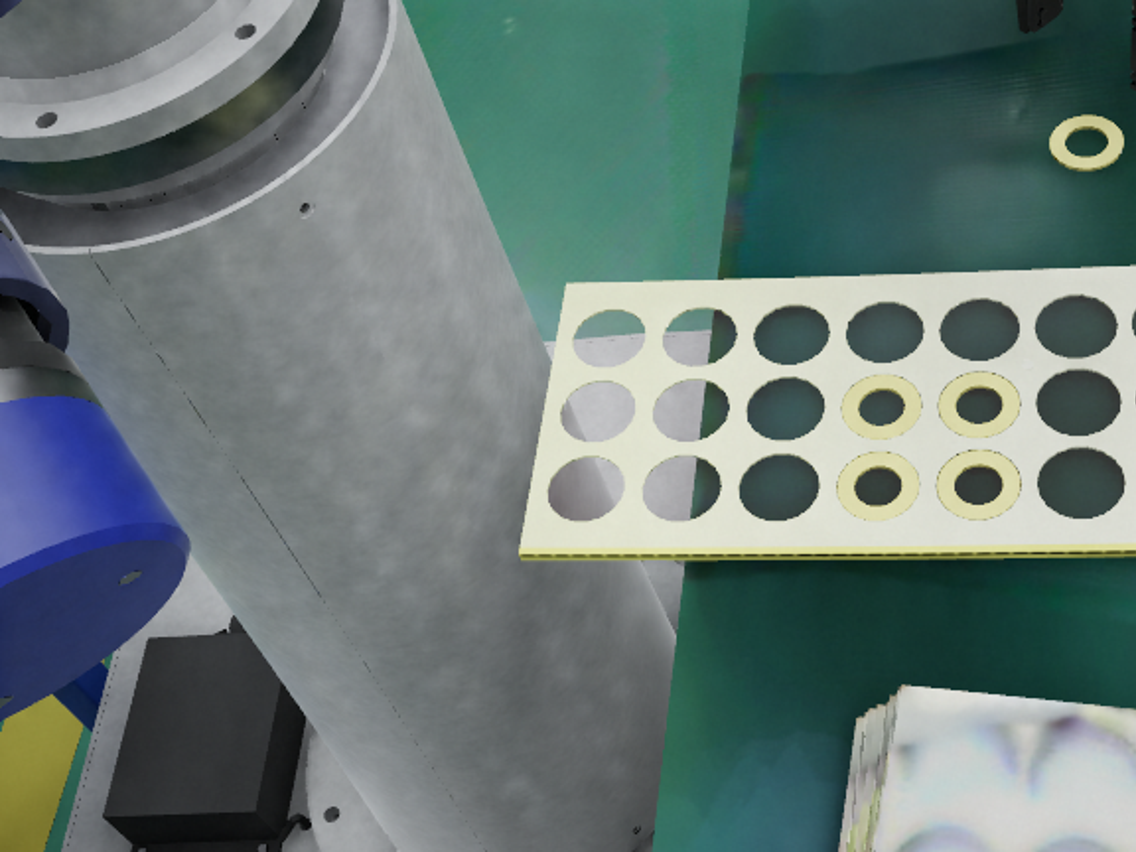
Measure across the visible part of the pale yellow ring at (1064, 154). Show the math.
Real size: about 2.4 cm
Edges: (1049, 143), (1123, 143)
Size in pixels = 1123 - 1049 = 74 px
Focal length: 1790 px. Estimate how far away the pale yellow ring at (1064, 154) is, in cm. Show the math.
Distance from the camera = focal length * real size / size in pixels = 1790 * 2.4 / 74 = 58.1 cm
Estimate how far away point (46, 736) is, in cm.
138.7
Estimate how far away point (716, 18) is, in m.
1.747
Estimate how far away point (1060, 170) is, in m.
0.579
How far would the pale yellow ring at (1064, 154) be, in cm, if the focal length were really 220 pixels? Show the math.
Distance from the camera = focal length * real size / size in pixels = 220 * 2.4 / 74 = 7.1 cm
